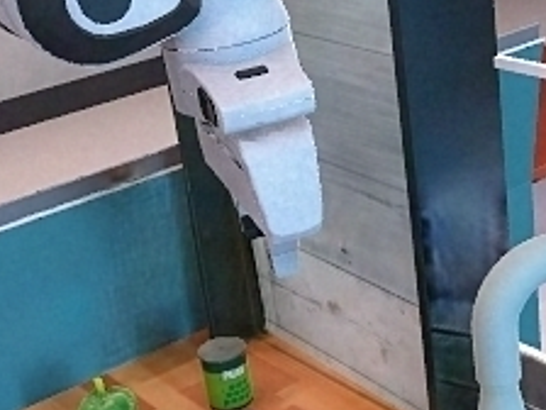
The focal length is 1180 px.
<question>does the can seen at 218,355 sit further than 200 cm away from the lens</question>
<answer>No.</answer>
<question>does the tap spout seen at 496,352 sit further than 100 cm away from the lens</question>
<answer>No.</answer>
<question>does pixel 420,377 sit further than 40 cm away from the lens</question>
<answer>Yes.</answer>
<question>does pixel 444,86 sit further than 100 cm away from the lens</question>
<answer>No.</answer>
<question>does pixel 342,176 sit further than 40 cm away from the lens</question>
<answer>Yes.</answer>
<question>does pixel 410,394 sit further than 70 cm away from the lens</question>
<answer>Yes.</answer>
